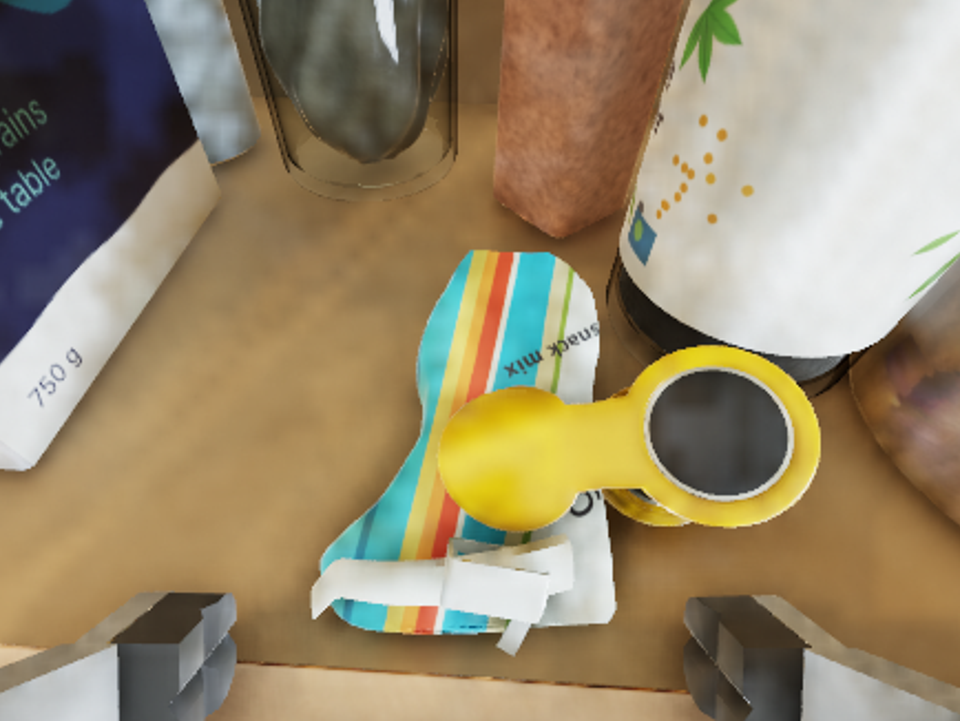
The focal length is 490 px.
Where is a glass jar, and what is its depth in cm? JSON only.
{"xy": [332, 49], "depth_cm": 16.3}
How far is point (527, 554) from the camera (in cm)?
9.6
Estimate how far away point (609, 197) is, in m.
0.20
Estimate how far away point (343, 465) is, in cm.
12.9
